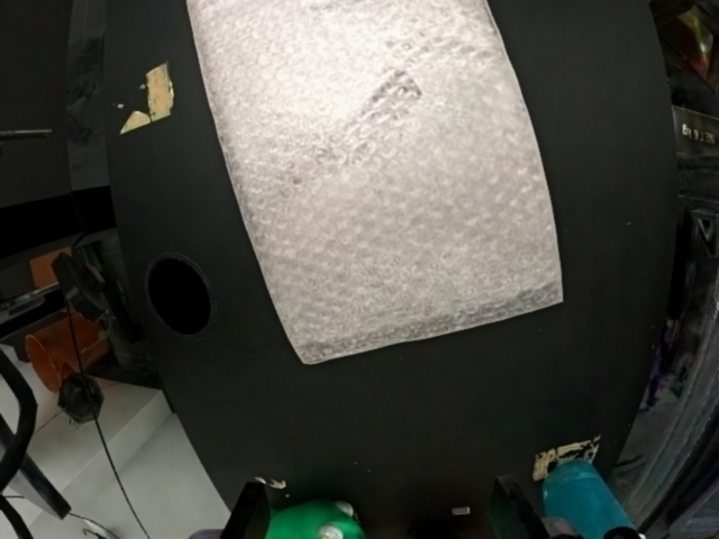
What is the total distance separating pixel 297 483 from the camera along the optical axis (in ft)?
1.038

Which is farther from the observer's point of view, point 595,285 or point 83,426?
point 83,426

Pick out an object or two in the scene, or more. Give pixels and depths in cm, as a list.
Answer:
- bubble wrap (325, 146): 21.0 cm

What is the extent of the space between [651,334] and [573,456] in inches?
5.81

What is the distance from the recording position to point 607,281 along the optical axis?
0.684 feet

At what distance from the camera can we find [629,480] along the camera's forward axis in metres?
0.542

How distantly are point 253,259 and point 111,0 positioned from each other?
1.063ft

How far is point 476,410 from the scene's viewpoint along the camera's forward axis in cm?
25.5

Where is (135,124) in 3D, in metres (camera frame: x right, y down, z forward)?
(-0.197, -0.128, 0.229)

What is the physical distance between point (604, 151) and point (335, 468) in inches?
14.52

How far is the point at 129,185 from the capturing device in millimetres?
246

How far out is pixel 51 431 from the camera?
84.0 cm

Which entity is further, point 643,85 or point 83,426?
point 83,426

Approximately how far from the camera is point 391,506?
308 mm

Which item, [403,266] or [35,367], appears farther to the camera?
[35,367]

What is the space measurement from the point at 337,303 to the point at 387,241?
0.058m

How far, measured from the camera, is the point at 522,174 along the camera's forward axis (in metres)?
0.195

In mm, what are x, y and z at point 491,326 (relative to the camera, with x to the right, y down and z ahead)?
(98, 42, 233)
